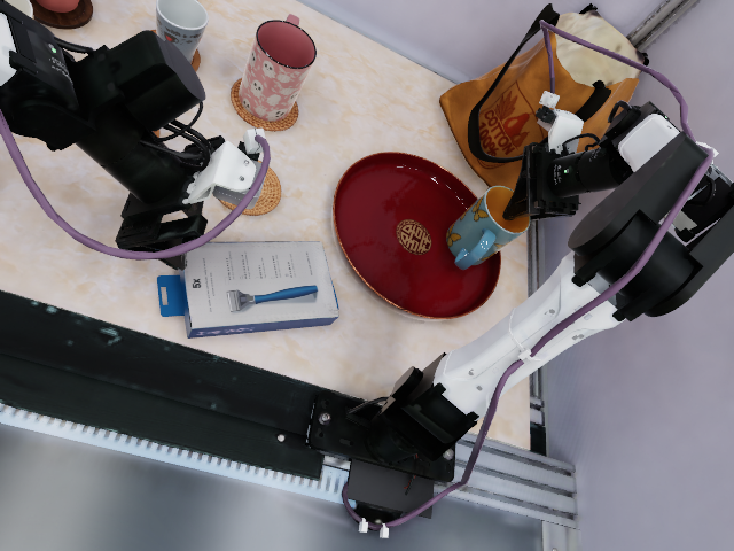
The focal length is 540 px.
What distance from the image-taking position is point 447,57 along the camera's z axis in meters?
1.105

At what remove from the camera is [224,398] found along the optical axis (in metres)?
0.635

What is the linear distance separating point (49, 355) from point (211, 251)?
0.683ft

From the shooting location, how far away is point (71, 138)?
0.431 metres

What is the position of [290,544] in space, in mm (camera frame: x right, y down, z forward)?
(-85, 298, 597)

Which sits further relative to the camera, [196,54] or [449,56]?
[449,56]

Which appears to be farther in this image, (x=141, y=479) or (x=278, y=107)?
(x=278, y=107)

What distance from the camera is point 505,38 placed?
105.1 cm

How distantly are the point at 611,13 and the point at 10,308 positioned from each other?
1.052 metres

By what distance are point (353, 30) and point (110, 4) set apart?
44.3 cm

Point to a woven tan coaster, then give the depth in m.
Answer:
(283, 122), 0.853 m

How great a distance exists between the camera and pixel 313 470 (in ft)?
2.105

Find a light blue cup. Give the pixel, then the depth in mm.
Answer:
[462,238], 854 mm

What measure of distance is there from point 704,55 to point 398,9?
1.753 ft

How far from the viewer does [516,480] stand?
0.769m

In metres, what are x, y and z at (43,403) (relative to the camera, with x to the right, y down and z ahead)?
(-0.333, 0.131, 0.554)

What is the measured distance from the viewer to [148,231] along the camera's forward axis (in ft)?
1.733

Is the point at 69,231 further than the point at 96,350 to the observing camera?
No

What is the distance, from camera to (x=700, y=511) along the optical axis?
62.4 cm

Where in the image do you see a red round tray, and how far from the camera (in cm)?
(369,216), 84.8 cm

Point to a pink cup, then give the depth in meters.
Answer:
(268, 78), 0.762 meters
